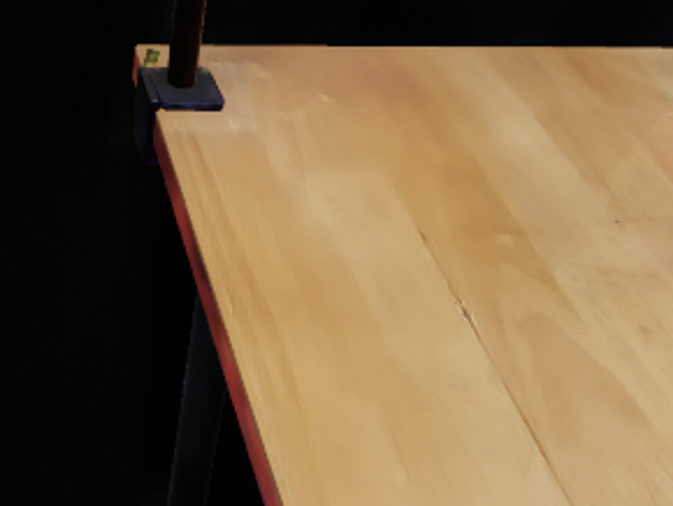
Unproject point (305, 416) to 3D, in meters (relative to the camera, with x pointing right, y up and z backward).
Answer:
(-0.016, -0.083, -0.462)

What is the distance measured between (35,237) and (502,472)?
0.533 meters

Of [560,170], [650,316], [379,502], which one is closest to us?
[379,502]

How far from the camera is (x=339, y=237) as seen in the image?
569 millimetres

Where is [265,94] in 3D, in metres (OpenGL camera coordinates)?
(-0.052, 0.116, -0.668)

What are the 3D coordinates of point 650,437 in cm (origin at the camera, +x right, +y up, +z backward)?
(17.1, -10.0, -50.2)

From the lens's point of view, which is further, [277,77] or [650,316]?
[277,77]

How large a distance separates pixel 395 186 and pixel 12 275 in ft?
1.394

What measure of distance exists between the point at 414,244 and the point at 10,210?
407 millimetres

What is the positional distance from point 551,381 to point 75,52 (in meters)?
0.447

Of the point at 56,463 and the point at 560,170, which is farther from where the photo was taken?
the point at 56,463

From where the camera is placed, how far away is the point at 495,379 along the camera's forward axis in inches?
20.04

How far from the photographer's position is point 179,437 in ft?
2.893

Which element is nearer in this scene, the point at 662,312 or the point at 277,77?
the point at 662,312

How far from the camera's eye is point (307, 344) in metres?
0.498

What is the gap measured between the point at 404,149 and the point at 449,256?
109mm

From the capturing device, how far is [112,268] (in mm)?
894

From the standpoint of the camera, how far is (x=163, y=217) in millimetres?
874

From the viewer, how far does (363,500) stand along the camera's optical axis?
0.434 metres

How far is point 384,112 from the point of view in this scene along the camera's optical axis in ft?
2.241

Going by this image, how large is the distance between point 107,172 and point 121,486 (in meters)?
0.526

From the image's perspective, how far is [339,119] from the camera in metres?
0.664

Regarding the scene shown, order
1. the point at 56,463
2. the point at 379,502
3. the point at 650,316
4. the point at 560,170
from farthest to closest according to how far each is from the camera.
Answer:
the point at 56,463, the point at 560,170, the point at 650,316, the point at 379,502
